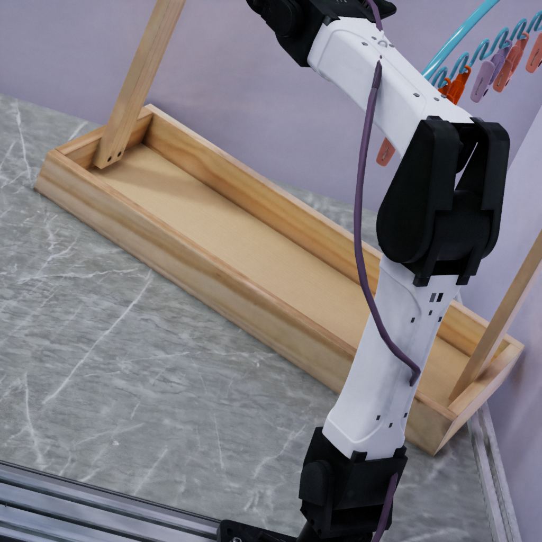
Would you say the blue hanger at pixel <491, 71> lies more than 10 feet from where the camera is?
Nope.
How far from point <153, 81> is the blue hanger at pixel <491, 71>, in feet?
Close to 1.7 feet.
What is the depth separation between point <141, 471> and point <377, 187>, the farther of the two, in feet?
Roughly 2.0 feet.
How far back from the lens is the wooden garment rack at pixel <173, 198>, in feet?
About 7.4 feet from the camera.
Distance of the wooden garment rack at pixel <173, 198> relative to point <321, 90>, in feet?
It's about 0.8 feet.
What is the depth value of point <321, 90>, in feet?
That's 7.7 feet.
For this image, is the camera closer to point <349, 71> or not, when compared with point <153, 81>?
Yep.
